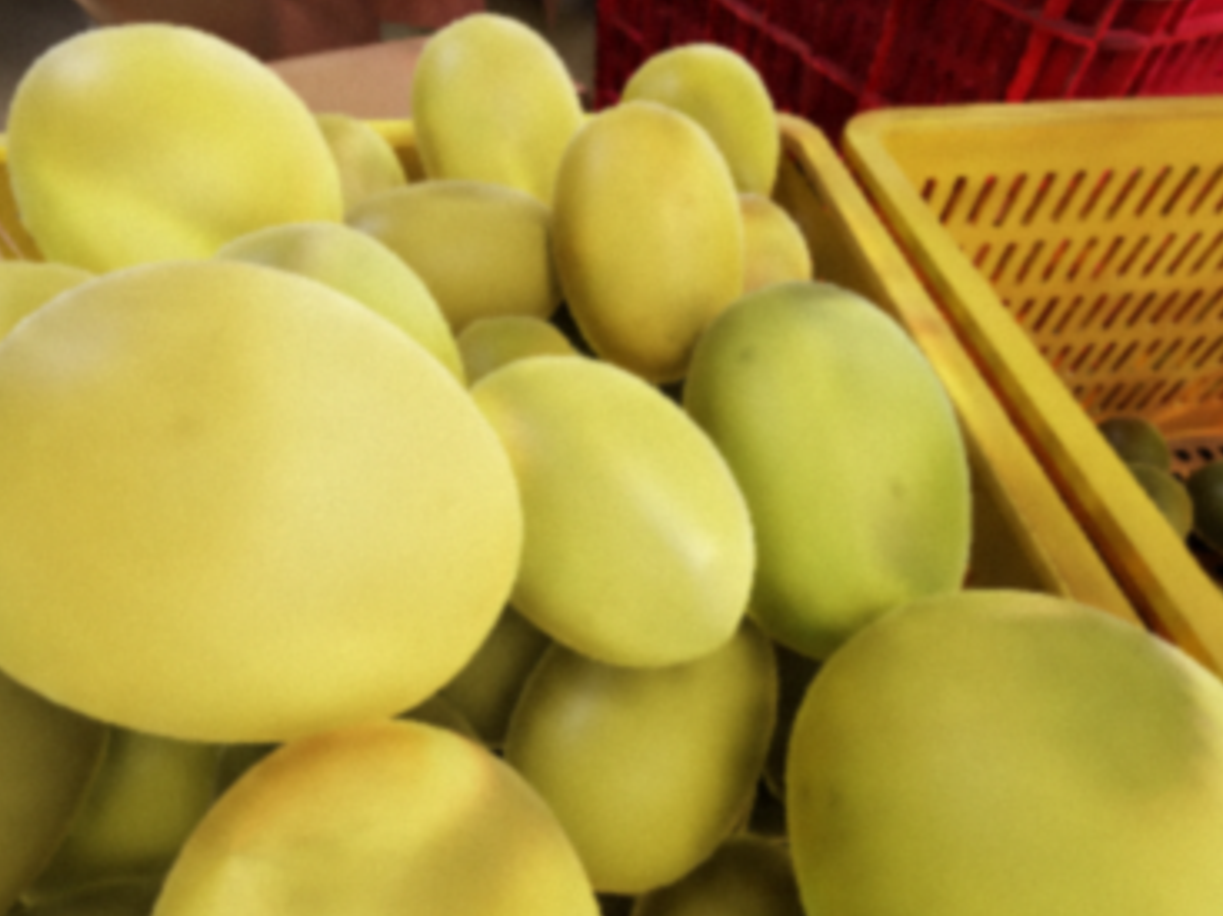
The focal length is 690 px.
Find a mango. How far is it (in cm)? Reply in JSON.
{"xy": [188, 524], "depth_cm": 7.3}
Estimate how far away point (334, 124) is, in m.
0.262
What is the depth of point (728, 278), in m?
0.195
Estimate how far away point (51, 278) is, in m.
0.122
